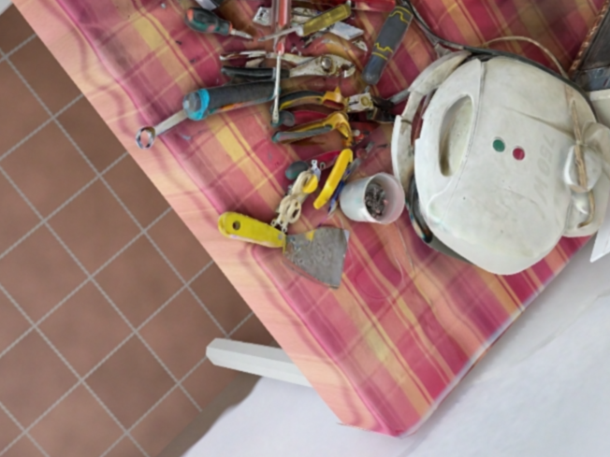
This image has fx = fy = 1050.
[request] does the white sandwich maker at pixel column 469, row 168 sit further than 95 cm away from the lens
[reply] Yes
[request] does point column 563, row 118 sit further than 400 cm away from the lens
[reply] No
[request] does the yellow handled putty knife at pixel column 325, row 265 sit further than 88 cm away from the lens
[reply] Yes
